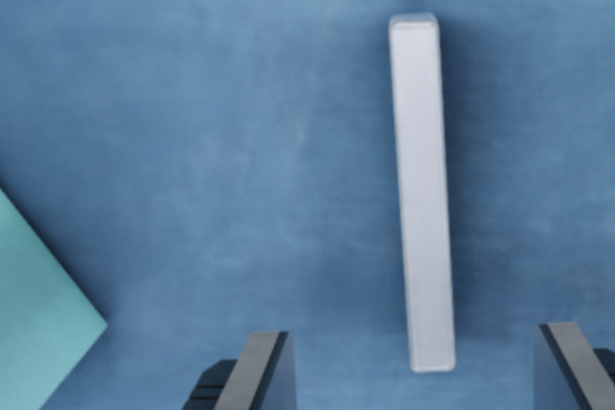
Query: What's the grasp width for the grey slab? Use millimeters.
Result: 12 millimeters
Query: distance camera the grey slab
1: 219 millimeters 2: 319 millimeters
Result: 1
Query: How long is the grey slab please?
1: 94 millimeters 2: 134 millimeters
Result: 1
